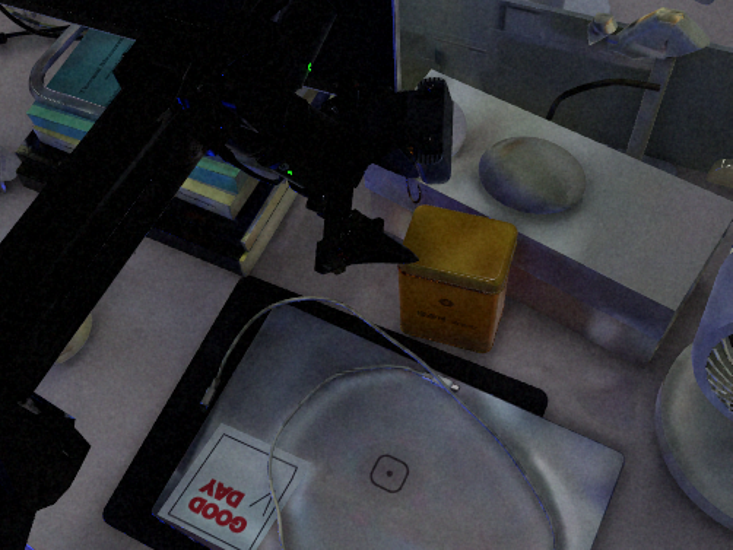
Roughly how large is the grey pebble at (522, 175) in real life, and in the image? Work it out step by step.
Physical span ≈ 8.4 cm
Edges: (478, 175), (585, 175)
Span in the image = 585 − 478 = 107 px
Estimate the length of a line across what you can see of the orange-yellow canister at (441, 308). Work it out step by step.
Physical span ≈ 9.3 cm
Edges: (400, 304), (502, 316)
Span in the image = √((502 − 400)² + (316 − 304)²) = 103 px
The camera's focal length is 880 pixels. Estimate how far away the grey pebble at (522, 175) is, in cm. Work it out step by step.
Depth = focal length × physical span / span in the image = 880 × 8.4 / 107 = 69.1 cm
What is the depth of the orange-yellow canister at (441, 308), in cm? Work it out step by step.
Depth = focal length × physical span / span in the image = 880 × 9.3 / 103 = 79.5 cm
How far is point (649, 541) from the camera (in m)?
0.70
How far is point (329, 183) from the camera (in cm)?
63.0
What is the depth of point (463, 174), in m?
0.76
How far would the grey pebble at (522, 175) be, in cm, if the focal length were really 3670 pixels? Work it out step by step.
Depth = focal length × physical span / span in the image = 3670 × 8.4 / 107 = 288.1 cm
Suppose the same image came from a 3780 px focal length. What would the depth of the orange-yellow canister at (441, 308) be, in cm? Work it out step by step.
Depth = focal length × physical span / span in the image = 3780 × 9.3 / 103 = 341.3 cm
